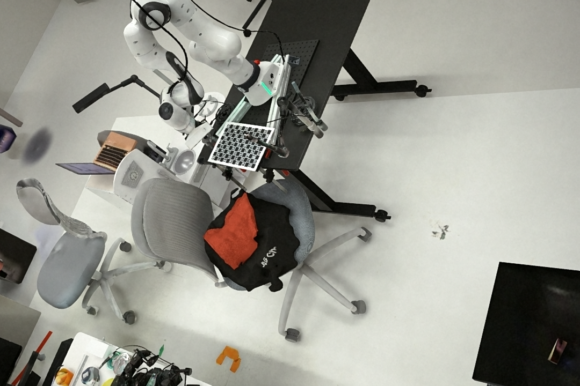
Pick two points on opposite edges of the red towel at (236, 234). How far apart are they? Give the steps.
True size ≈ 22.3 cm
Endpoints: (218, 254), (254, 216)
Size in pixels = sqrt((254 - 218)^2 + (254 - 216)^2) = 52 px
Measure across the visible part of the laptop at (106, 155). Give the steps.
True size ≈ 34.3 cm
Endpoints: (76, 173), (135, 140)
Size in pixels = sqrt((135 - 76)^2 + (173 - 140)^2) = 68 px
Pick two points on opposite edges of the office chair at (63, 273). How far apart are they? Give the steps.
True size ≈ 51.5 cm
Endpoints: (46, 302), (91, 229)
Size in pixels = sqrt((91 - 46)^2 + (302 - 229)^2) = 86 px
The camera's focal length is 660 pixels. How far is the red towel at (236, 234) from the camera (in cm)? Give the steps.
Distance = focal length * true size / size in pixels = 660 * 22.3 / 52 = 283.0 cm
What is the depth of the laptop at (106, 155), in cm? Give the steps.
Distance = focal length * true size / size in pixels = 660 * 34.3 / 68 = 332.9 cm
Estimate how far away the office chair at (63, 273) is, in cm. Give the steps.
Distance = focal length * true size / size in pixels = 660 * 51.5 / 86 = 395.2 cm
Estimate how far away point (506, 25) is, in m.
3.312
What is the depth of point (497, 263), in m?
2.760
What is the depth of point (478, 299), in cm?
273.9
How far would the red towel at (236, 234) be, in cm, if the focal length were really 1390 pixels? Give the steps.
Distance = focal length * true size / size in pixels = 1390 * 22.3 / 52 = 596.1 cm
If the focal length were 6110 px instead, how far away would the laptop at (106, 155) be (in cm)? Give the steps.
Distance = focal length * true size / size in pixels = 6110 * 34.3 / 68 = 3082.0 cm
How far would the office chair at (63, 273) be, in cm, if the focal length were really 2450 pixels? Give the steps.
Distance = focal length * true size / size in pixels = 2450 * 51.5 / 86 = 1467.2 cm
